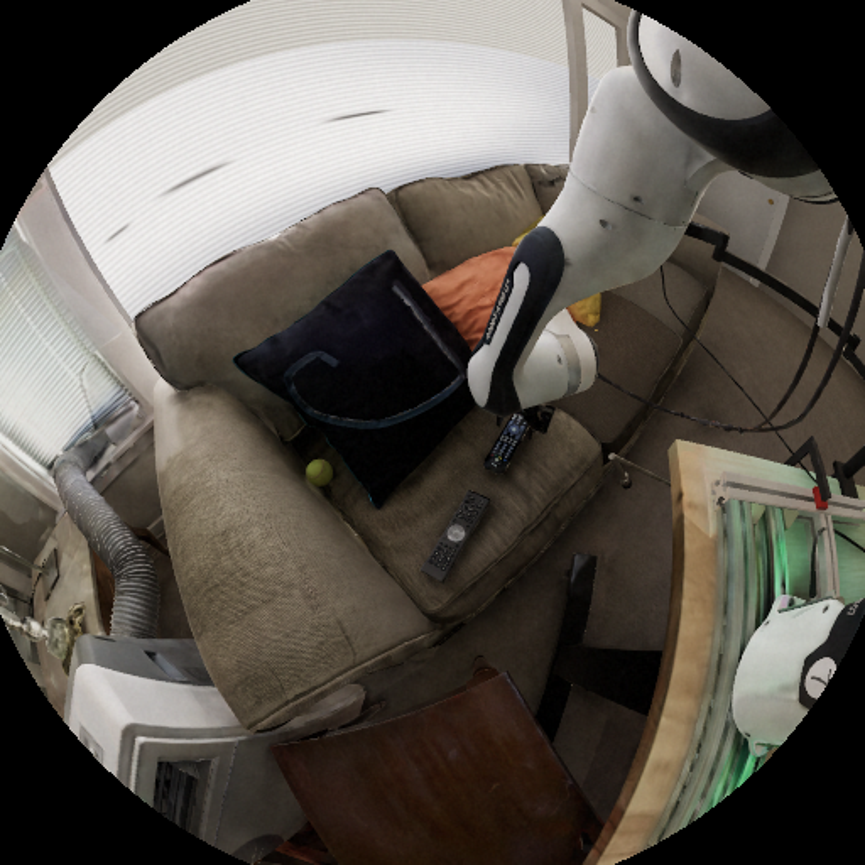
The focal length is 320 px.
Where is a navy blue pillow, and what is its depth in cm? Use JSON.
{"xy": [352, 360], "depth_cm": 55.2}
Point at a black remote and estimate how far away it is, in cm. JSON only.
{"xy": [509, 438], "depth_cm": 67.8}
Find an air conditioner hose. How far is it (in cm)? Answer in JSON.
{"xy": [95, 517], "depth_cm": 48.7}
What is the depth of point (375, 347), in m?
0.57
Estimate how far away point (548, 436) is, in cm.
70.4
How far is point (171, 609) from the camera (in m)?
0.93
